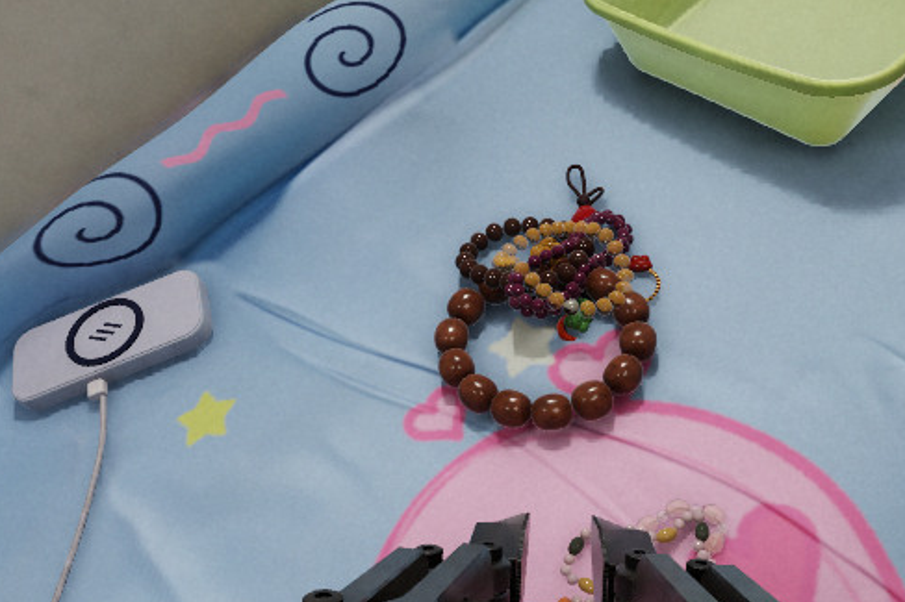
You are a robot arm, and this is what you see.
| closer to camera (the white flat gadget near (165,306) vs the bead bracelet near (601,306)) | bead bracelet |
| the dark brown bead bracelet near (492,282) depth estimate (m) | 0.37 |
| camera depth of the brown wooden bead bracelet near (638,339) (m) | 0.34 |
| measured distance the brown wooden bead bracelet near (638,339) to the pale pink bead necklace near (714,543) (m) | 0.09 |
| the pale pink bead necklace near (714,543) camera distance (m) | 0.30 |
